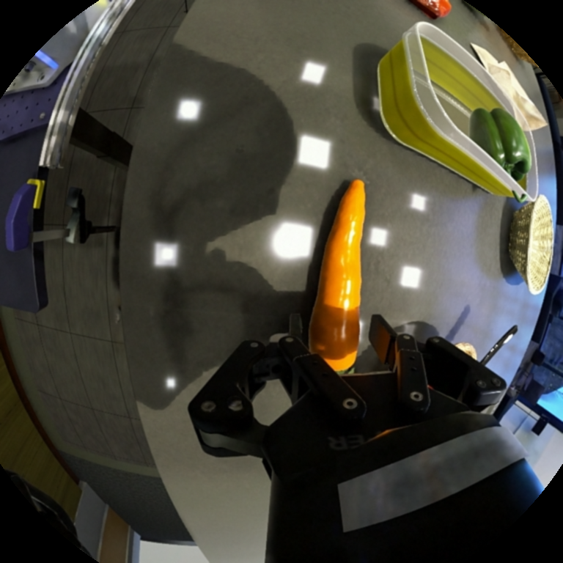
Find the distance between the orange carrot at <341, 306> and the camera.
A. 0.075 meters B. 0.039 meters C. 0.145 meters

C

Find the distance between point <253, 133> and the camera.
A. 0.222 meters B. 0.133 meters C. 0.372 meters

B

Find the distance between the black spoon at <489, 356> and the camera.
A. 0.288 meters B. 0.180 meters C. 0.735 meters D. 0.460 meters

B

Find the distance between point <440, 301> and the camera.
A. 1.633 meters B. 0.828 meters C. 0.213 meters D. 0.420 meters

C

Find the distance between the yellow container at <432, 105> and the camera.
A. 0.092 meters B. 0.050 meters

A

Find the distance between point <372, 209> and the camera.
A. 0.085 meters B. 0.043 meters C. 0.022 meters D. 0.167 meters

D

